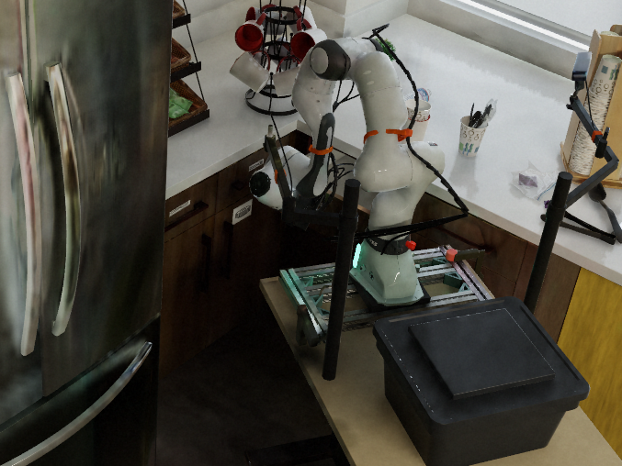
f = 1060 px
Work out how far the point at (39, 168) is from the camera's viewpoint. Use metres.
The camera is 2.19m from the point at (39, 168).

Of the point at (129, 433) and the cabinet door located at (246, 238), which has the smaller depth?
Going with the point at (129, 433).

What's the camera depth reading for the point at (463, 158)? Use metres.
Approximately 3.41m.

